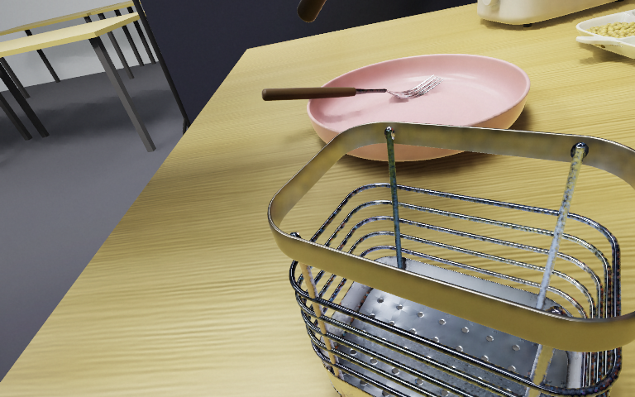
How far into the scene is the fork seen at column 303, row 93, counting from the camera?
Roughly 0.362 meters from the viewpoint.
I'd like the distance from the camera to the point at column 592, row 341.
The point at column 592, row 341 sits about 0.068 meters away.
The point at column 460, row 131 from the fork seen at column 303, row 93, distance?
They're about 0.252 meters apart.
